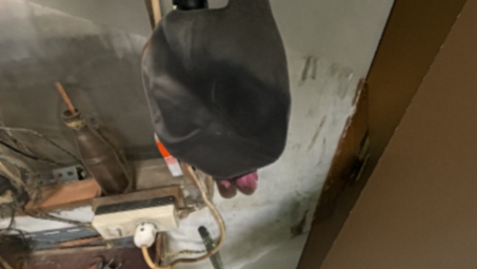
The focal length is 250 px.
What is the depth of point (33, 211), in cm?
45.8
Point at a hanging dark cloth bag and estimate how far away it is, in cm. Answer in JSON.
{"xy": [210, 83], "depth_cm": 22.1}
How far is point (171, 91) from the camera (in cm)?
24.4
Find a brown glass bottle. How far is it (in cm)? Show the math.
Pixel: (104, 172)
Edge pixels: (64, 110), (124, 193)
Span in pixels = √((124 − 64)² + (193 − 110)²) = 102 px
Actual span ≈ 17.7 cm
Distance = focal length × actual span / span in pixels = 250 × 17.7 / 102 = 43.4 cm
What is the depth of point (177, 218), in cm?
46.4
